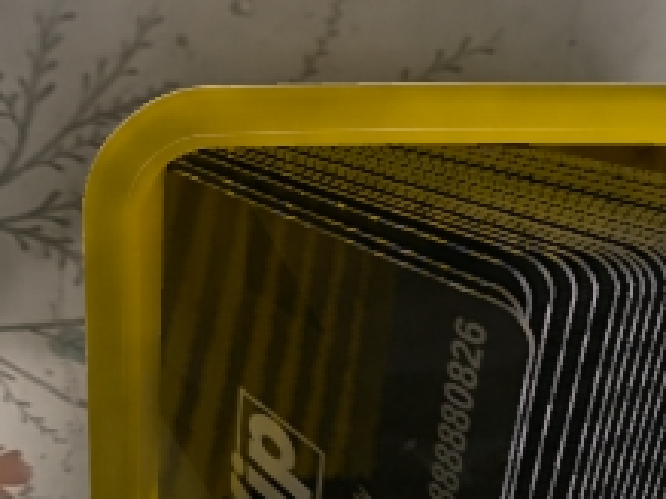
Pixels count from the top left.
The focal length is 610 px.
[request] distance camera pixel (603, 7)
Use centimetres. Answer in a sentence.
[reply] It's about 10.8 centimeters away.
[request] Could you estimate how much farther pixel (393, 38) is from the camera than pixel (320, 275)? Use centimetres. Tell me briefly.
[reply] 2.6 centimeters, approximately.
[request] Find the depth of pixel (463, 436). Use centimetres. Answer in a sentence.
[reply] It's about 6.7 centimeters away.
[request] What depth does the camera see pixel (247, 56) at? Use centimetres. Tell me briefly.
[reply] 9.3 centimeters.
